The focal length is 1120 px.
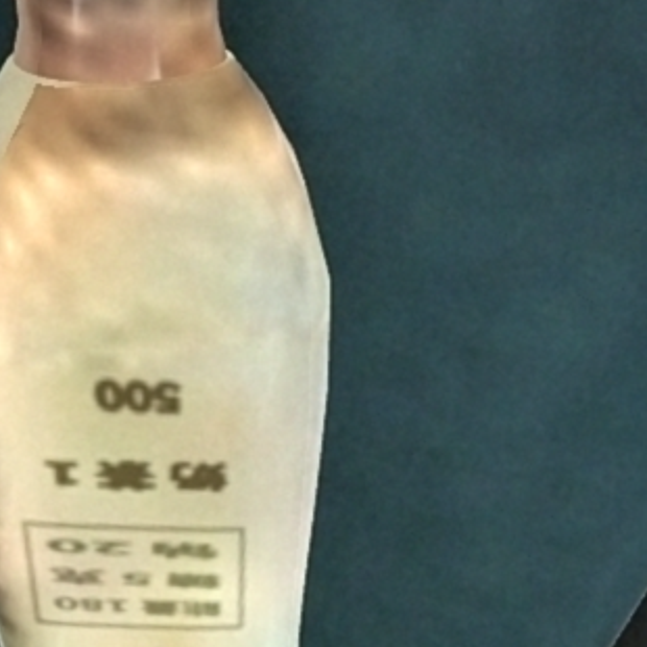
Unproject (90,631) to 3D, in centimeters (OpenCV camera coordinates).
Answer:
(-3.6, 4.8, 16.9)

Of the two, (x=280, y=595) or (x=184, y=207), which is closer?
(x=184, y=207)

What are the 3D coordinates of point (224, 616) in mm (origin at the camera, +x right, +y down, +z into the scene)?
(-15, 45, 170)

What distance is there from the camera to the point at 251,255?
0.15 metres

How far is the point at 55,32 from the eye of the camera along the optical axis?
0.14 m

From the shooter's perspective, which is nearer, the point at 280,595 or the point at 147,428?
the point at 147,428

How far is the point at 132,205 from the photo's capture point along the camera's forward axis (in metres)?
0.14

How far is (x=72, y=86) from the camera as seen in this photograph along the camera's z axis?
0.14 meters

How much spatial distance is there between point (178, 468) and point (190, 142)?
4.4cm

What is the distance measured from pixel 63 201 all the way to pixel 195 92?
0.02 meters

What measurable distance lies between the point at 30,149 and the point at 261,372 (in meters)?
0.04

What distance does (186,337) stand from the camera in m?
0.15

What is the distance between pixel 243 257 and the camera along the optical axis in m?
0.15

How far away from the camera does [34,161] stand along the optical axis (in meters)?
0.14

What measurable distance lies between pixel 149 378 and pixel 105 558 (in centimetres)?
3.2

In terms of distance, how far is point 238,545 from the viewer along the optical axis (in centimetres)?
16.4
